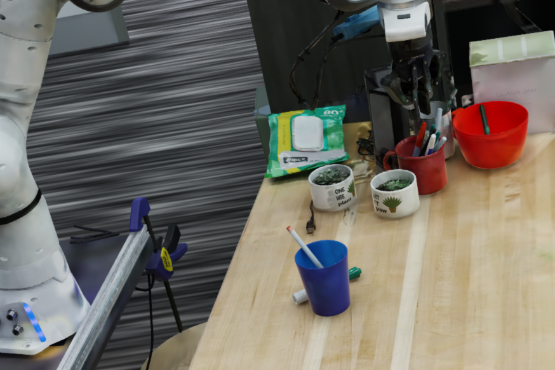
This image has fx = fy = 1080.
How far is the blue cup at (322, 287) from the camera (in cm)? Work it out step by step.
True size ≈ 11.8 cm
Opposite edges: (320, 240), (324, 316)
Size in pixels = √((324 − 320)² + (316 − 240)²) = 76 px
Distance from the camera = focal length × true size ÷ size in pixels = 1080 × 11.8 ÷ 76 = 167.7 cm
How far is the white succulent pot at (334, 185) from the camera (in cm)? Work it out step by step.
True size ≈ 8.0 cm
Opposite edges: (311, 192), (354, 184)
Size in pixels = √((354 − 311)² + (192 − 184)²) = 44 px
Distance from the camera = focal length × true size ÷ size in pixels = 1080 × 8.0 ÷ 44 = 196.4 cm
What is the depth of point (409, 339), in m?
1.592
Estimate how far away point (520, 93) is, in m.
2.012
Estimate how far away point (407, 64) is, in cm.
178.8
